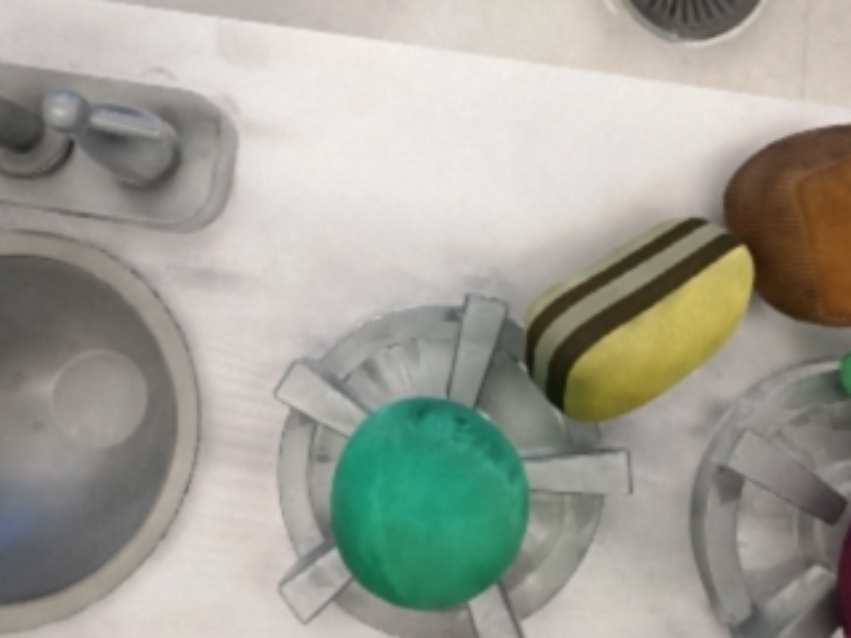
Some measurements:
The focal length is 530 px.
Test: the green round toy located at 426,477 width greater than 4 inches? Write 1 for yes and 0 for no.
0
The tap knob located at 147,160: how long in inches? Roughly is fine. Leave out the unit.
2
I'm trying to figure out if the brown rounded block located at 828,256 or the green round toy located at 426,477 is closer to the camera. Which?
green round toy
